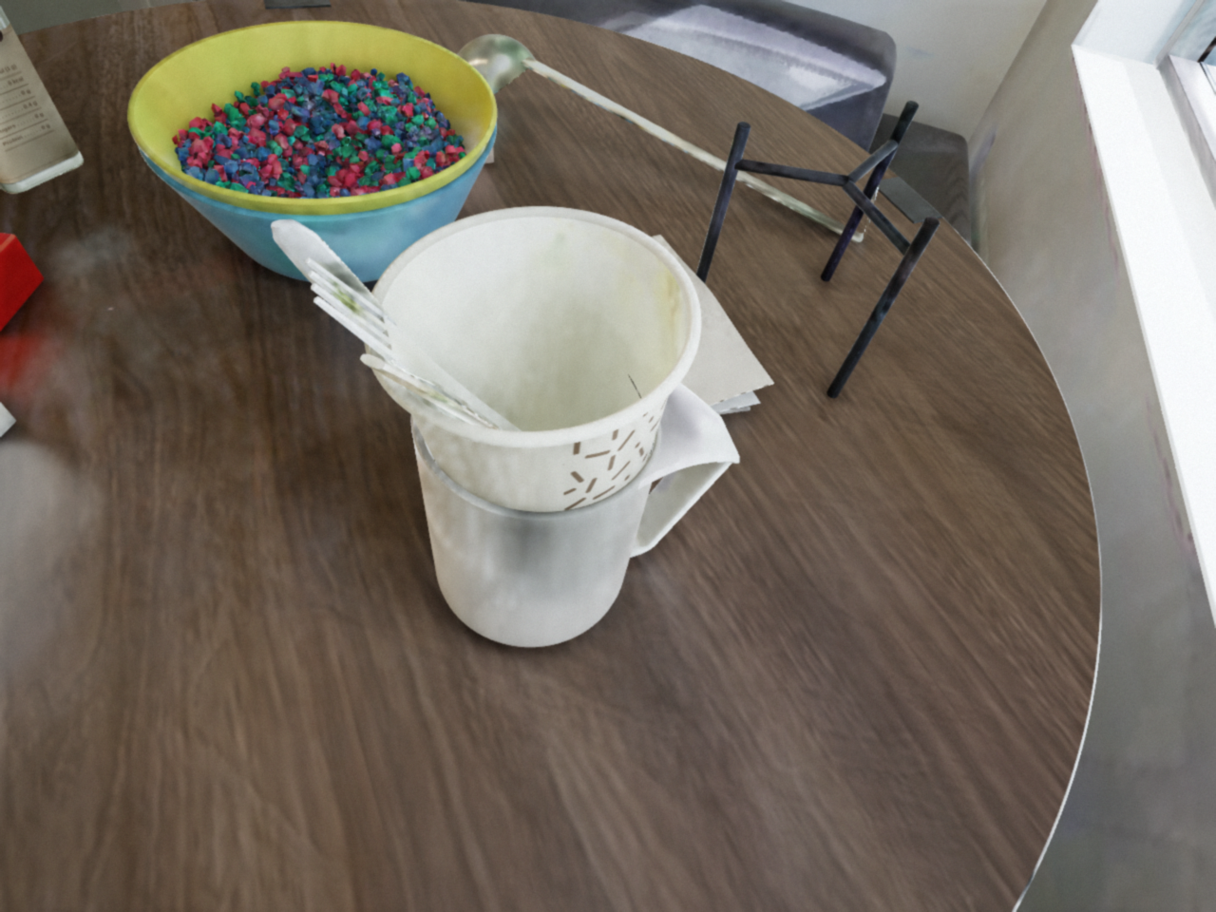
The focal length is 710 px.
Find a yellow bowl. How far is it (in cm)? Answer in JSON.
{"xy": [199, 65], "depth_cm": 38.2}
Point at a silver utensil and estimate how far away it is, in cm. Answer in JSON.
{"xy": [498, 66], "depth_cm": 46.2}
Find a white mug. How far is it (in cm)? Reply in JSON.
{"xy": [505, 558], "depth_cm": 21.8}
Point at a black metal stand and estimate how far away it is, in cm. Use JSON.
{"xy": [718, 217], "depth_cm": 36.1}
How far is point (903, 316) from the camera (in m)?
0.432
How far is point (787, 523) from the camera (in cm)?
33.2
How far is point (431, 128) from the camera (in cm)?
39.8
